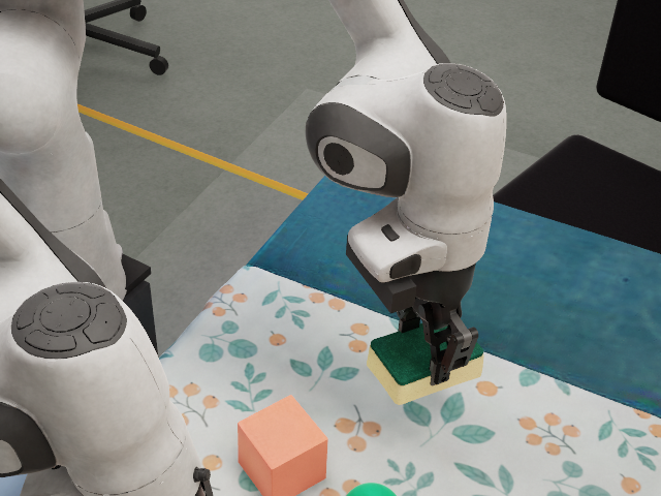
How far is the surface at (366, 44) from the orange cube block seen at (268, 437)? 40.4cm or so.
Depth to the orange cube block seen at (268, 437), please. 99.3cm, roughly.
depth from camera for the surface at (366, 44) Looks like 94.1cm.
